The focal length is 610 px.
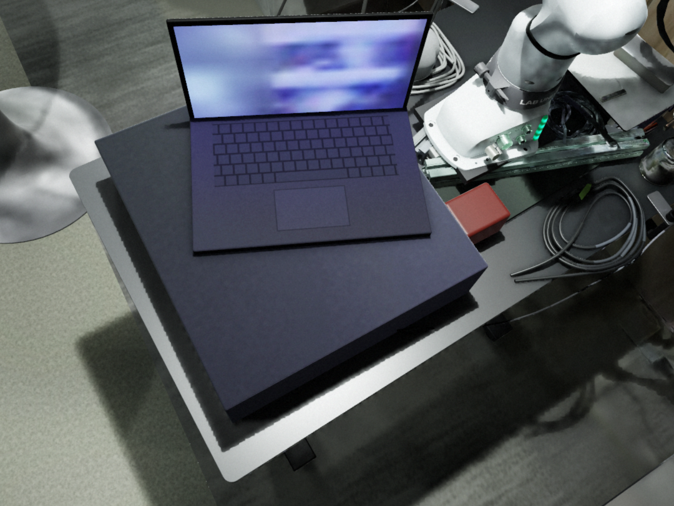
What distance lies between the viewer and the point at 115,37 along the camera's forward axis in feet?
7.532

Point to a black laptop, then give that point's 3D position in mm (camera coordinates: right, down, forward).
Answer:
(288,133), at (-78, -191, 970)

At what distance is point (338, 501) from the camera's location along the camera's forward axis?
1732 mm

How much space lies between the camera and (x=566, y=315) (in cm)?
199.4

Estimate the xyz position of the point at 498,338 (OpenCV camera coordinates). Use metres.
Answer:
(0.493, 0.260, 1.857)

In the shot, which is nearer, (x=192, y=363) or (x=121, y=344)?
(x=192, y=363)

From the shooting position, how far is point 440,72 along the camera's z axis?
1215 millimetres

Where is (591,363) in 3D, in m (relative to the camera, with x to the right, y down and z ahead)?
(0.813, 0.351, 1.938)

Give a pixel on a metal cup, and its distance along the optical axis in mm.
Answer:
[666,170], 1108 mm

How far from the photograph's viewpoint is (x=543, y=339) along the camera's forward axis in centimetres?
195.7

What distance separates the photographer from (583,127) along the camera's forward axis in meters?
1.162

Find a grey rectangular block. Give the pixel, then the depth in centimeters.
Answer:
(643, 63), 115.2 centimeters

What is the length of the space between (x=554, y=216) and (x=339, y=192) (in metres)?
0.421

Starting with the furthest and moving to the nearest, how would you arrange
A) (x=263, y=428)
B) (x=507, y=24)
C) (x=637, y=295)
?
1. (x=637, y=295)
2. (x=507, y=24)
3. (x=263, y=428)

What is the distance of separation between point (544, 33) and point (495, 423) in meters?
1.317

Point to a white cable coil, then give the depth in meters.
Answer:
(454, 55), 1.220 meters

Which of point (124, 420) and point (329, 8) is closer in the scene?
point (124, 420)

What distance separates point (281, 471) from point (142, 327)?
0.603 metres

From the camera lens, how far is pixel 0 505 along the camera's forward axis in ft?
5.485

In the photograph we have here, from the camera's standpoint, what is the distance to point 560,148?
1113 millimetres

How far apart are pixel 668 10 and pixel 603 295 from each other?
0.928 metres
